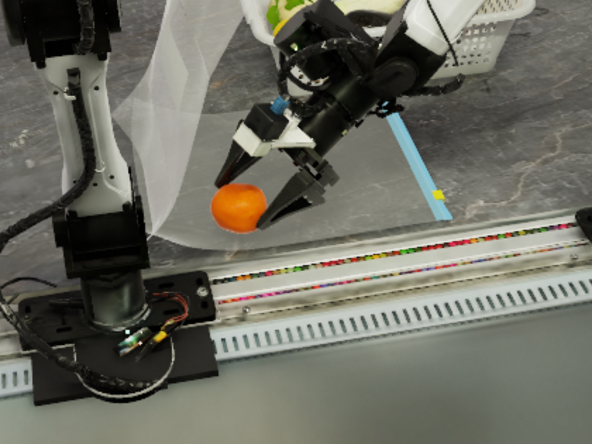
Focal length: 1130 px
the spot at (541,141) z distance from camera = 1367 mm
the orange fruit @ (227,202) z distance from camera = 1211 mm
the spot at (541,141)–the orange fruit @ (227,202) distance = 403 mm
